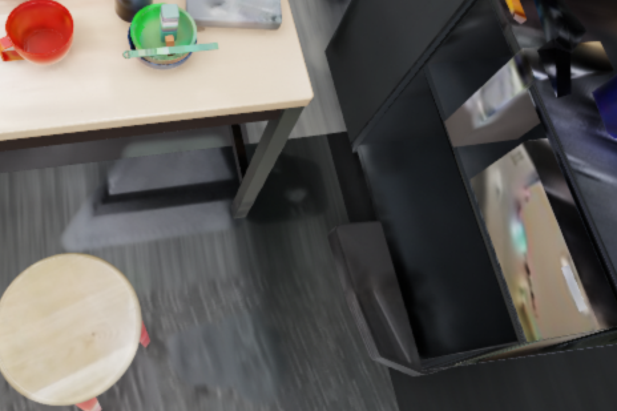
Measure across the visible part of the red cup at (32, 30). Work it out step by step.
Physical size ≈ 14.4 cm
Opposite edges: (5, 27), (74, 35)
Size in the image = sqrt((74 - 5)^2 + (35 - 27)^2) = 69 px
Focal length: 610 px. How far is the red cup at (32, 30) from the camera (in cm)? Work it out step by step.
Distance from the camera = focal length * physical size / size in the image = 610 * 14.4 / 69 = 127.3 cm
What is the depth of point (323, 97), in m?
2.511
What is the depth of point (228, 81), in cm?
135.6
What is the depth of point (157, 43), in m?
1.357
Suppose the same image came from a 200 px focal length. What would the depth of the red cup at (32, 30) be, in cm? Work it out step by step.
Distance from the camera = focal length * physical size / size in the image = 200 * 14.4 / 69 = 41.7 cm
